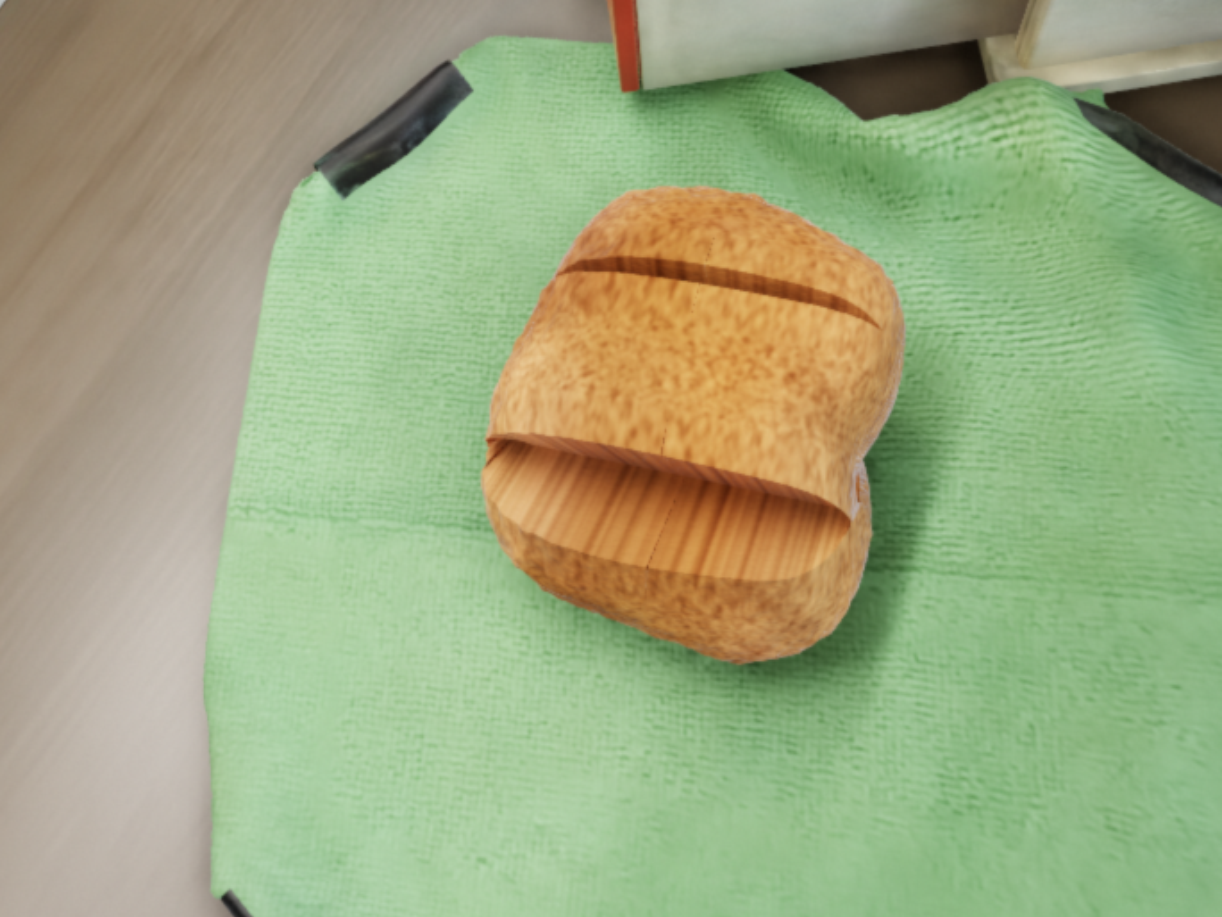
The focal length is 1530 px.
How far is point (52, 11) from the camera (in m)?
0.481
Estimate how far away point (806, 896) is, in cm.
35.0
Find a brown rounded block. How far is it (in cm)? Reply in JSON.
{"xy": [763, 349], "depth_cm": 32.8}
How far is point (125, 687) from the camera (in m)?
0.398
